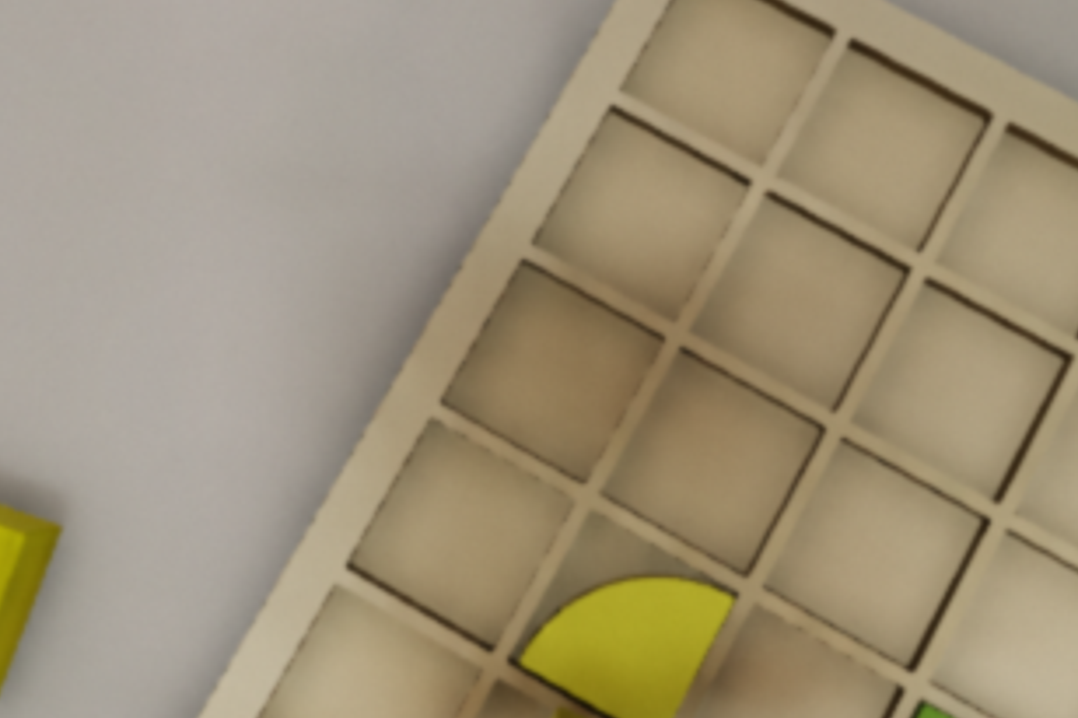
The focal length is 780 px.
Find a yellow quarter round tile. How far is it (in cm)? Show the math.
Location: (649, 674)
Endpoints: (588, 701), (660, 575)
Span in the image = √((660 − 588)² + (701 − 575)²) = 145 px
True span ≈ 2.2 cm
Depth = focal length × true span ÷ span in the image = 780 × 2.2 ÷ 145 = 11.8 cm
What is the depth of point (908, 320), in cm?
12.8
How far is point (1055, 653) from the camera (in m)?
0.12
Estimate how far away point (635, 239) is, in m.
0.13
